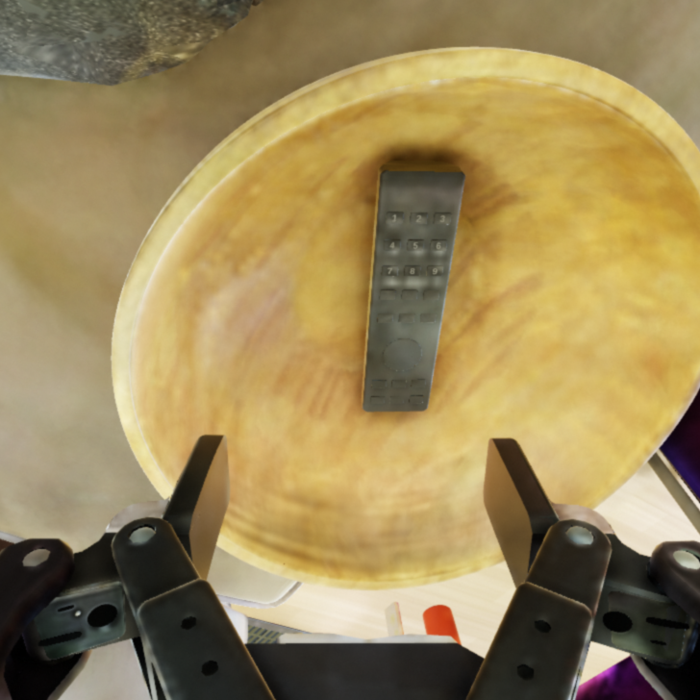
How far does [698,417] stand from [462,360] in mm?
137

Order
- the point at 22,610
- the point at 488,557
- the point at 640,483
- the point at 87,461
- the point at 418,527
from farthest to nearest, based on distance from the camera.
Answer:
the point at 640,483 → the point at 87,461 → the point at 418,527 → the point at 488,557 → the point at 22,610

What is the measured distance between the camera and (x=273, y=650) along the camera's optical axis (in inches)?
3.52

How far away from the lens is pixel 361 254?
331mm

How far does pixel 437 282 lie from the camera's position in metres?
0.309

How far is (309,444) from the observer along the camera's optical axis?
0.357 meters

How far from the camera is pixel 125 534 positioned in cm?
10.9

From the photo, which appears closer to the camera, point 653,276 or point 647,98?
point 647,98

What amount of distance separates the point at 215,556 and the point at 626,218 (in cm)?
41.3

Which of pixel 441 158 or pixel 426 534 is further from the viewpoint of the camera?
pixel 426 534

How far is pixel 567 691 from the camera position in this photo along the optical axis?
7.7cm

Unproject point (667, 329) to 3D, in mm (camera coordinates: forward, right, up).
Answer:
(284, 162, 11)

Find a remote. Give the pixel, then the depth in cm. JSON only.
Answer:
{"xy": [405, 362], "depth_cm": 33.8}

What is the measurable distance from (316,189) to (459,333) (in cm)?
14.0

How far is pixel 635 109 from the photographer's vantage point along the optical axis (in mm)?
196

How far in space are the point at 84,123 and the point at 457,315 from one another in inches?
9.54

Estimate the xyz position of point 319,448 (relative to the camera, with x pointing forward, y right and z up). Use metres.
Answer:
(0.360, -0.020, -0.064)

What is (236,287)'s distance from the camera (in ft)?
1.007
